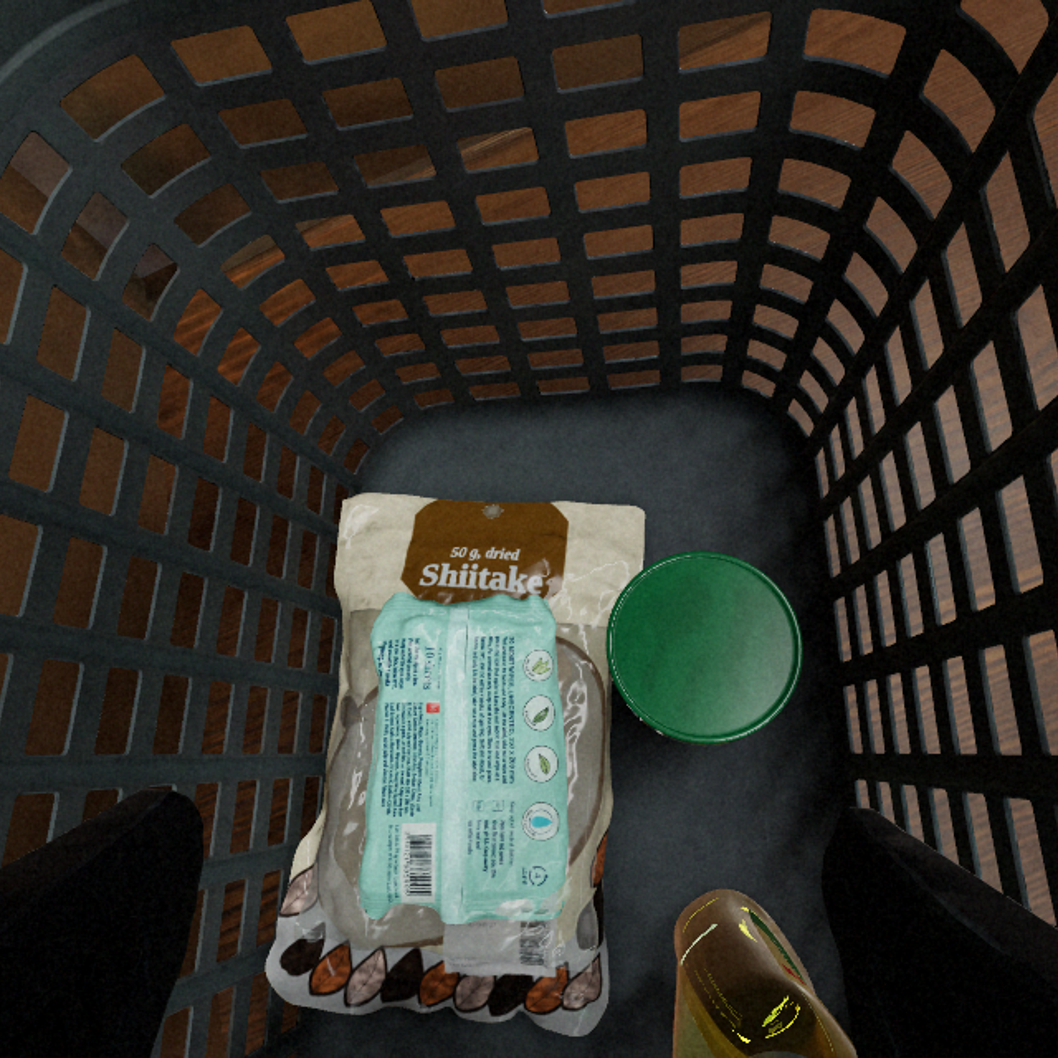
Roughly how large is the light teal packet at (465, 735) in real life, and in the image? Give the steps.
True size: about 12.5 cm
Opposite edges: (461, 924), (469, 601)
Apparent size = sqrt((469 - 461)^2 + (924 - 601)^2) = 323 px
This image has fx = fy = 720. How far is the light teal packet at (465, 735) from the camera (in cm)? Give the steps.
Distance = focal length * true size / apparent size = 720 * 12.5 / 323 = 27.9 cm
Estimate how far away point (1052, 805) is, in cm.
15.6
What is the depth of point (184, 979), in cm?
24.2
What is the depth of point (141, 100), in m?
0.374
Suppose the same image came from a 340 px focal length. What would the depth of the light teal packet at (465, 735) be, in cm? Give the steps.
Distance = focal length * true size / apparent size = 340 * 12.5 / 323 = 13.2 cm
